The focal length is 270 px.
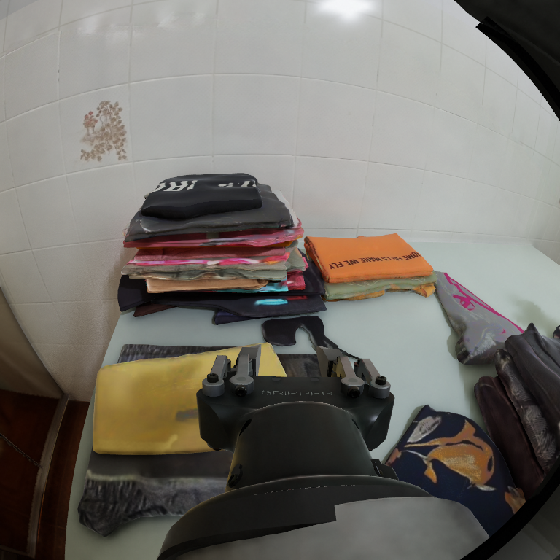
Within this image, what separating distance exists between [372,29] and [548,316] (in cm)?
88.1

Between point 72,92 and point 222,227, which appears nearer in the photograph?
point 222,227

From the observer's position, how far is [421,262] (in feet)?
1.816

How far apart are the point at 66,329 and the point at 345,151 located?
104.9cm

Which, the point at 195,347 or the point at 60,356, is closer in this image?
the point at 195,347

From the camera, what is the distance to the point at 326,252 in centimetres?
56.2

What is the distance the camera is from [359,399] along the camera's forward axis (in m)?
0.112

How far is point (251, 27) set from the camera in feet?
1.383

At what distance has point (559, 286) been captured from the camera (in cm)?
63.0

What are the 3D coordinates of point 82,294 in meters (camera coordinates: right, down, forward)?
(-0.616, 0.047, 0.697)

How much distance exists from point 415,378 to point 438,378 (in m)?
0.042

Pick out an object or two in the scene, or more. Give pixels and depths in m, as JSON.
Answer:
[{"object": "folded garment", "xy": [243, 262], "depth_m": 0.424}]

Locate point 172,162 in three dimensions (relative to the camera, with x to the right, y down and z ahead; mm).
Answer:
(-252, -274, 568)

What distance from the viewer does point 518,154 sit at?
2.245ft

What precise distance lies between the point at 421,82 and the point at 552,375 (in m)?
0.731

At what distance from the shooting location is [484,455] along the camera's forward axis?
22.3 centimetres

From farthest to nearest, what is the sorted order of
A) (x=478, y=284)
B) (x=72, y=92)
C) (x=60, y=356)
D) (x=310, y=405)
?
(x=60, y=356), (x=478, y=284), (x=72, y=92), (x=310, y=405)

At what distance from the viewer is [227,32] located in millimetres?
420
